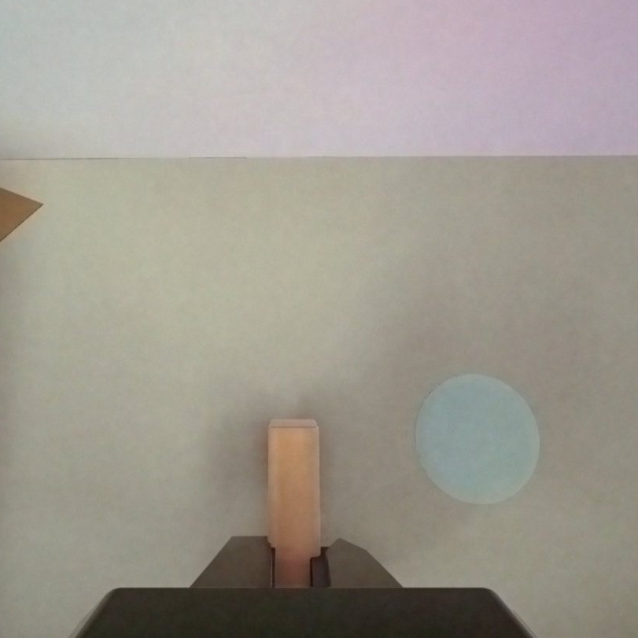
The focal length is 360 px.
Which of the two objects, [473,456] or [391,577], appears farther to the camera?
[473,456]

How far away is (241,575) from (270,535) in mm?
12

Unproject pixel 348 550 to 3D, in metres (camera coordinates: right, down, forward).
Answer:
(0.005, 0.047, 0.078)

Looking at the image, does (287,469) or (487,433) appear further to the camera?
(487,433)

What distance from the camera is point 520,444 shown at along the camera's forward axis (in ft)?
0.353

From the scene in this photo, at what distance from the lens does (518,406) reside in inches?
4.25

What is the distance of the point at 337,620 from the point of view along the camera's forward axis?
22 millimetres

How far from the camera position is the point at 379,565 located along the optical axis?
0.072 meters

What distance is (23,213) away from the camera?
9.8cm

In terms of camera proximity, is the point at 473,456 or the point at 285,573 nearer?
the point at 285,573

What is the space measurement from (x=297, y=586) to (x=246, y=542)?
0.013 m

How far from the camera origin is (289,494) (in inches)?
3.01

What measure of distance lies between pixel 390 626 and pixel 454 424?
3.60 inches

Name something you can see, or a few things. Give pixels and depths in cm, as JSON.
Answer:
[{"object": "thin light wooden stick", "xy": [296, 438], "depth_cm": 7.8}]

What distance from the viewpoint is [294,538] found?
0.076 metres

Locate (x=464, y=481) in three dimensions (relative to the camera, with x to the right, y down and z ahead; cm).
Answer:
(3.8, 4.3, 10.5)

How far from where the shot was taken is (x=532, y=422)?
10.8 cm
